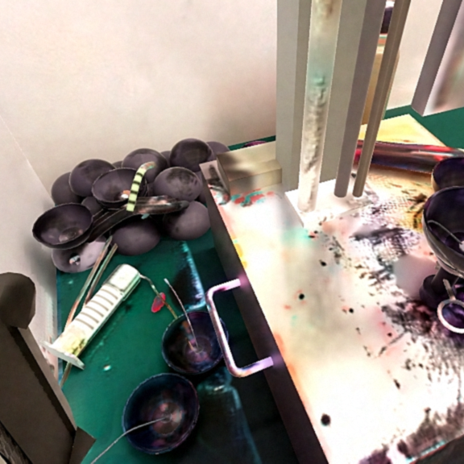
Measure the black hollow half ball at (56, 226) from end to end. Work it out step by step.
Physical span ≈ 8.0 cm
Opposite edges: (33, 226), (93, 226)
Apparent span = 93 − 33 = 60 px
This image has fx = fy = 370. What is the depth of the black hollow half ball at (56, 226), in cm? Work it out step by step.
Distance from the camera = focal length × physical span / apparent span = 370 × 8.0 / 60 = 49.3 cm
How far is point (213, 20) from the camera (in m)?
0.593
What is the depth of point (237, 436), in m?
0.400
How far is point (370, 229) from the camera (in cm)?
38.1
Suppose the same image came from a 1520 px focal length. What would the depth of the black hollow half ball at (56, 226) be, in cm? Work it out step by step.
Distance from the camera = focal length × physical span / apparent span = 1520 × 8.0 / 60 = 202.7 cm
